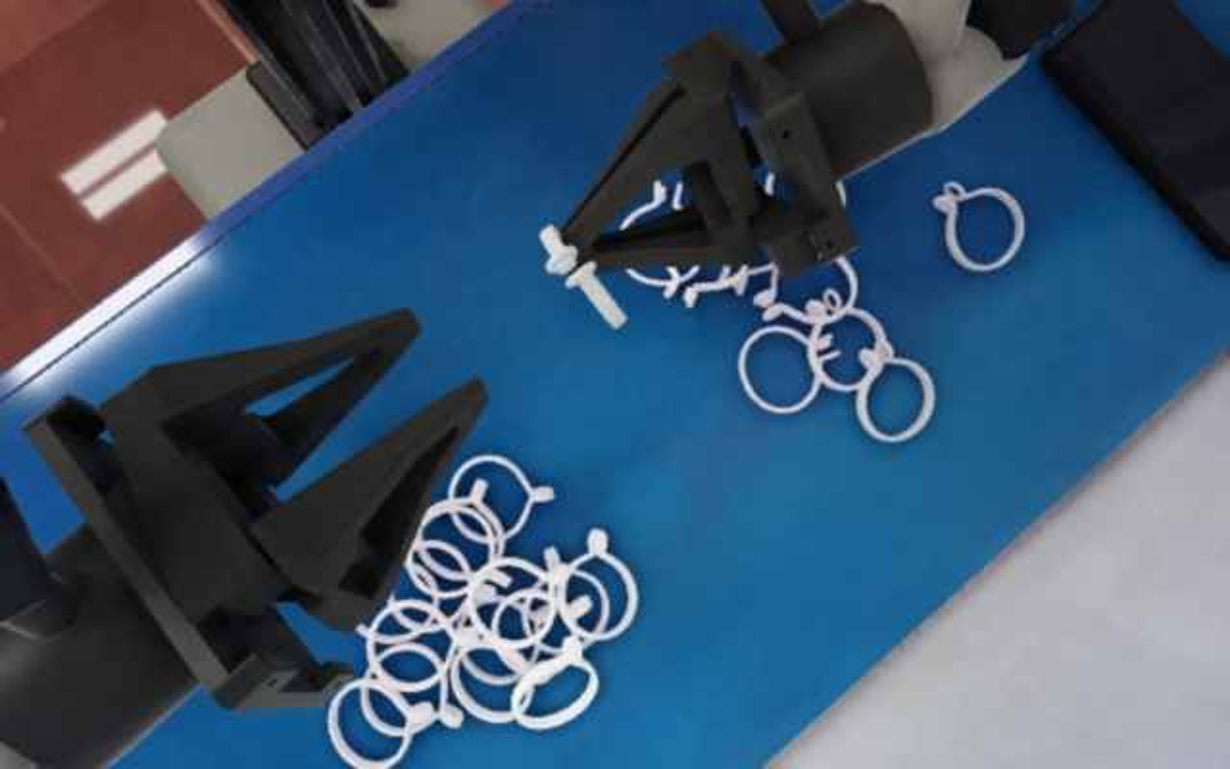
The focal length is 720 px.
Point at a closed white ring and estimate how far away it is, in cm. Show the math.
Location: (556, 579)
Endpoints: (470, 581), (555, 613)
Apparent size = √((555 - 470)² + (613 - 581)²) = 91 px
True size ≈ 4.4 cm
Depth = focal length × true size / apparent size = 720 × 4.4 / 91 = 34.8 cm
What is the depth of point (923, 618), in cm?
39.7
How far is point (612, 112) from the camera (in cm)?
40.0
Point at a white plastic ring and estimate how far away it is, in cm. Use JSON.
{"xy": [610, 314], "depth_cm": 27.1}
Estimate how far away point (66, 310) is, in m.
1.094
